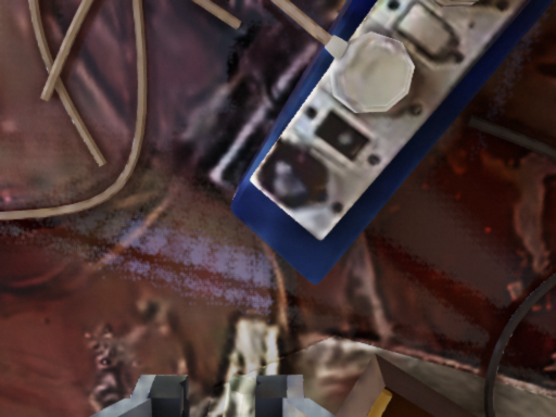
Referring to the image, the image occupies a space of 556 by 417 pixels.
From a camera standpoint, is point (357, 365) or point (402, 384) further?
point (357, 365)

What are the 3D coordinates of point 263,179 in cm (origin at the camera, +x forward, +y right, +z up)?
(32.9, -0.8, 1.6)

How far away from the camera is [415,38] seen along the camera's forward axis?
30.6 centimetres

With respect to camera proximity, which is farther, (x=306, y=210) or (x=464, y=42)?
(x=306, y=210)

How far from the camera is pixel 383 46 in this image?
0.283 metres

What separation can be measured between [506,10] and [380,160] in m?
0.097

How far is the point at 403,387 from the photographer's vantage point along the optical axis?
1.271 ft

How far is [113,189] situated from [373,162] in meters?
0.168

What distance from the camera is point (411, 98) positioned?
0.315 metres

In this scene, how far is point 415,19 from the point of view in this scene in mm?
304

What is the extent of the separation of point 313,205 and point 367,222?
0.034 m

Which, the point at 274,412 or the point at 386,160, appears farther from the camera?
the point at 386,160

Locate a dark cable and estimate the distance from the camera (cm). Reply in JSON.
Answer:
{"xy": [494, 357], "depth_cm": 41.0}

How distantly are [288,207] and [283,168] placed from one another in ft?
0.073

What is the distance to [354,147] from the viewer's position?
323 millimetres

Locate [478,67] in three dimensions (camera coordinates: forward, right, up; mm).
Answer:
(317, 106, 74)

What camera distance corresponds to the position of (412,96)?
315 millimetres

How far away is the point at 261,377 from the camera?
0.608ft

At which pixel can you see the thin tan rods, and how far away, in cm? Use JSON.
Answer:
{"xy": [55, 74], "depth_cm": 36.2}
